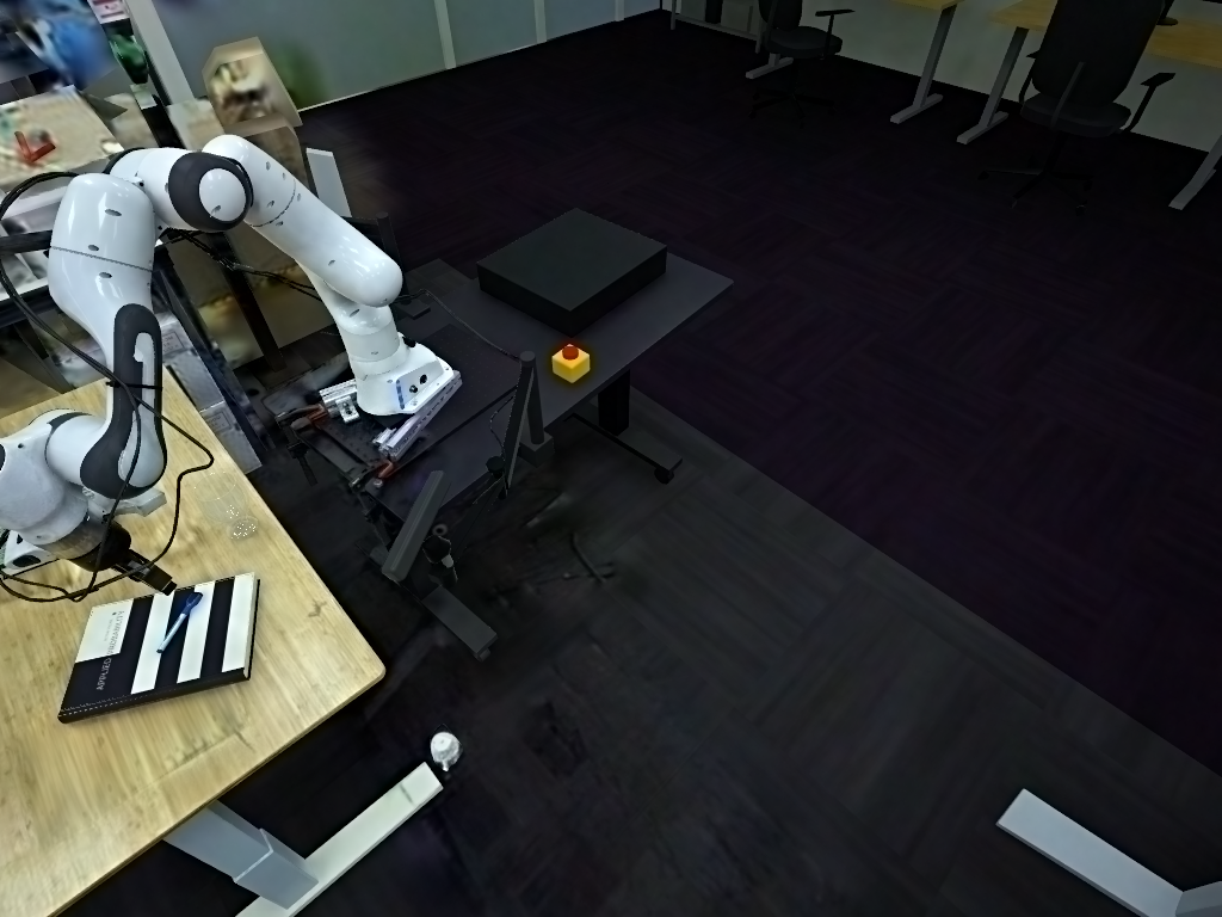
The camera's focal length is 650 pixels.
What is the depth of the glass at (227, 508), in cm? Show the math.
Physical span: about 14.7 cm
Opposite edges: (210, 474), (242, 538)
Span in pixels = sqrt((242 - 210)^2 + (538 - 474)^2) = 72 px
Depth = focal length * physical span / span in pixels = 650 * 14.7 / 72 = 132.7 cm
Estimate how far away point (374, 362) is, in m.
1.362
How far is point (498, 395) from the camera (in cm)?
156.8
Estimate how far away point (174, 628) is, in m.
1.165
